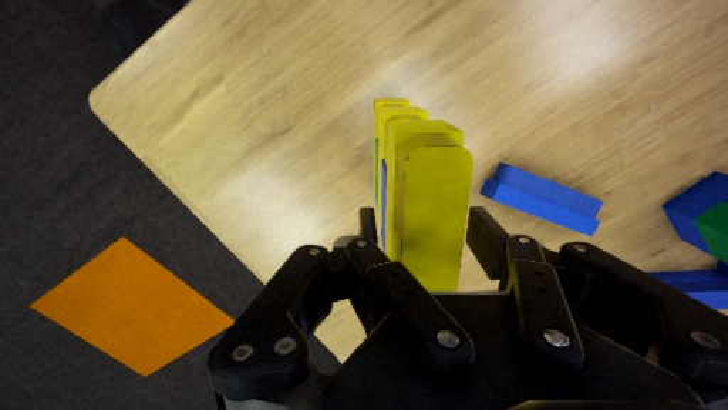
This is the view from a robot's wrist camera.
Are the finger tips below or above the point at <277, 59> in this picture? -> Below.
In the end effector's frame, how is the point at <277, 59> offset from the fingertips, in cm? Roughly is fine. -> Left 11 cm / up 9 cm / forward 17 cm.
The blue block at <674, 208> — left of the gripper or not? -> No.
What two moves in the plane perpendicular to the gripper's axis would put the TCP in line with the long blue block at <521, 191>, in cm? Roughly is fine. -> Right 13 cm / down 4 cm.
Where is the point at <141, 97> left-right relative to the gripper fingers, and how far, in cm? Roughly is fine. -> Left 25 cm.
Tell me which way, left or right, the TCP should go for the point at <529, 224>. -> Right.
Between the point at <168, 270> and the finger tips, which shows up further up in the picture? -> The finger tips.
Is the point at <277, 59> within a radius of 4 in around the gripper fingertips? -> No.
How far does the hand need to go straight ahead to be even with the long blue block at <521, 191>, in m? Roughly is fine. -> Around 0.15 m.
